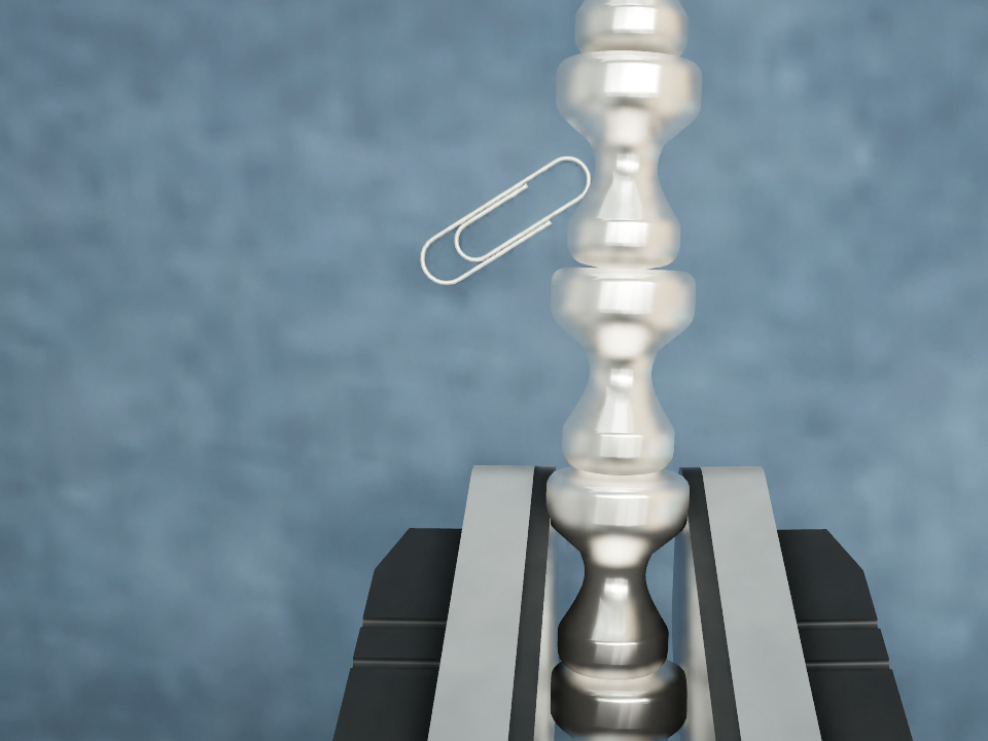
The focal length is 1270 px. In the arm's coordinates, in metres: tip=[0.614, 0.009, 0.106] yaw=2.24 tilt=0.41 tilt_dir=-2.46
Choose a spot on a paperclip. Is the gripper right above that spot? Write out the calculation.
Paperclip: pixel (560, 159)
Spot straight below the gripper: (611, 414)
Error right in the image ~ -0.007 m
Error up in the image ~ 0.036 m
Image right, in the arm's axes = (cos(yaw), sin(yaw)) = (cos(2.24), sin(2.24)) = (-0.620, 0.784)
Image up, in the arm's axes = (-sin(yaw), cos(yaw)) = (-0.784, -0.620)
Move = error right * image right + error up * image up = -0.007 * (-0.620, 0.784) + 0.036 * (-0.784, -0.620) = (-0.024, -0.028) m
Target = tip + move = (0.614, 0.009) + (-0.024, -0.028) = (0.590, -0.019) m
Distance to move = sqrt((-0.024)**2 + (-0.028)**2) = 0.037 m
Lined up (within 0.02 m)? 0.037 >= 0.02, so no
